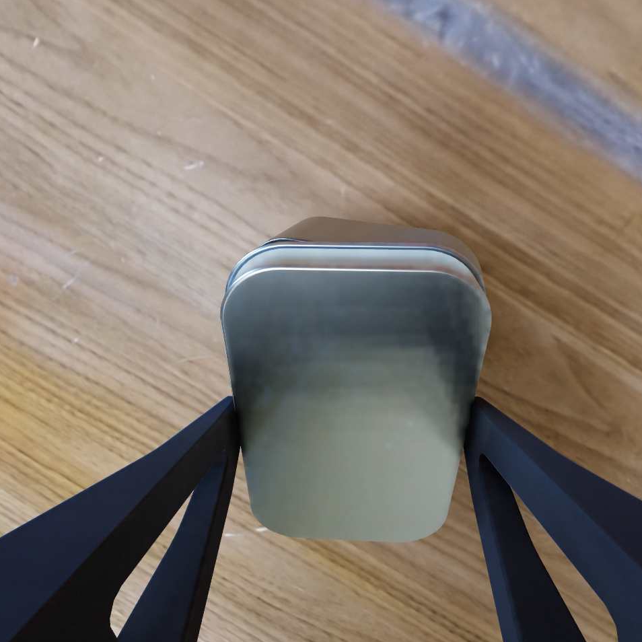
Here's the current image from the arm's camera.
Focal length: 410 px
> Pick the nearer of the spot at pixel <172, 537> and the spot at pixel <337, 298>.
the spot at pixel <337, 298>
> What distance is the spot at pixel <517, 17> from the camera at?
roughly 15.8 centimetres
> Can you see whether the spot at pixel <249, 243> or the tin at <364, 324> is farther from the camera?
the spot at pixel <249, 243>
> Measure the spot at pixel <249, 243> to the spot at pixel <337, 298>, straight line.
roughly 10.9 centimetres
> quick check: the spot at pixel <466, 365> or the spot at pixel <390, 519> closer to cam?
the spot at pixel <466, 365>
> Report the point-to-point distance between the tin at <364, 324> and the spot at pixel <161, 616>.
roughly 7.4 centimetres
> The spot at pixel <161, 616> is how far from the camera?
roughly 8.5 centimetres
